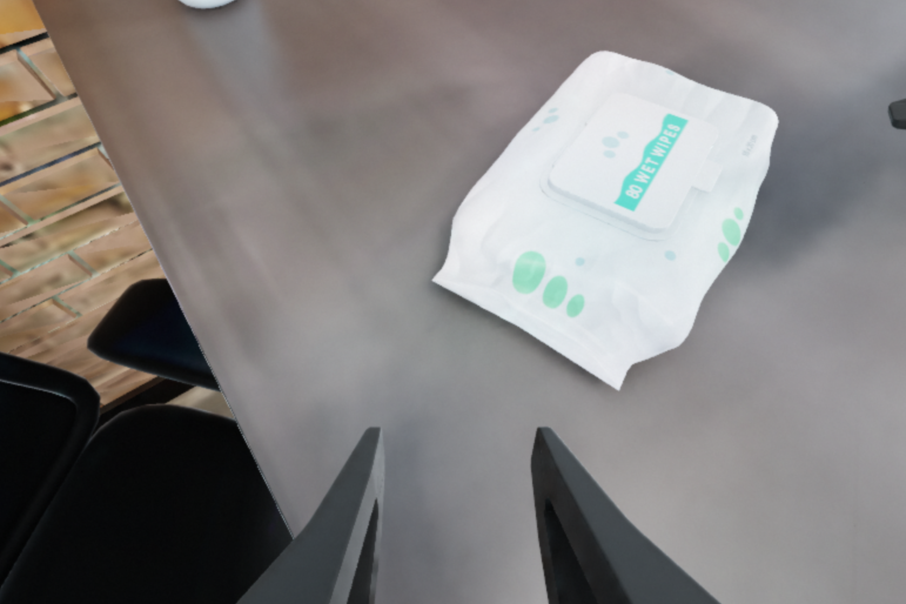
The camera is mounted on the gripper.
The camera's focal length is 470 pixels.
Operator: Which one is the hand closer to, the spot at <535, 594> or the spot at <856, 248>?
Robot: I'd say the spot at <535, 594>.
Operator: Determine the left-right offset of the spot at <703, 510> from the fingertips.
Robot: 0.114 metres right.
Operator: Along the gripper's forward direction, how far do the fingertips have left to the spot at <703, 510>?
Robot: Looks like 0.045 metres.
